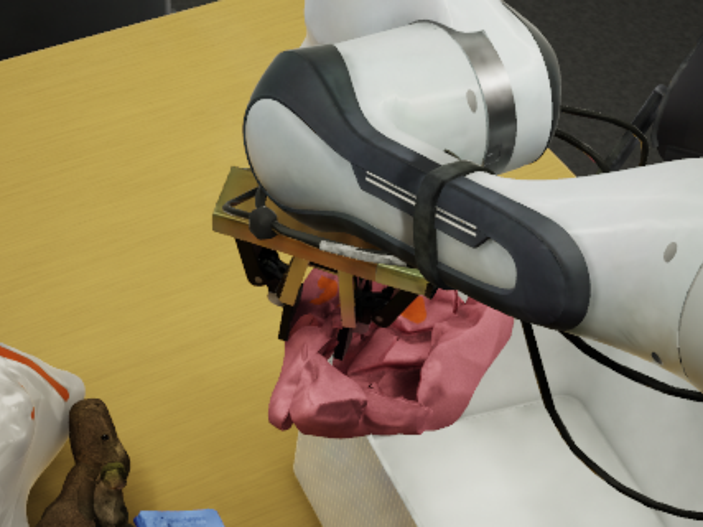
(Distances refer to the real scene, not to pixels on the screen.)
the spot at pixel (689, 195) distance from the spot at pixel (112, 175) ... 1.04 m
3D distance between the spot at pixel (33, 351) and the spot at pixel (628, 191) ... 0.89 m
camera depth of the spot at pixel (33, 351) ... 1.93 m
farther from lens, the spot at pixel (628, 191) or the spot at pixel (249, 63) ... The spot at pixel (249, 63)
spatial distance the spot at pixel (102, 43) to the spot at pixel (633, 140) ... 0.53 m
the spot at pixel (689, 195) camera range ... 1.13 m
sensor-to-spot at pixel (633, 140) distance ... 2.32 m
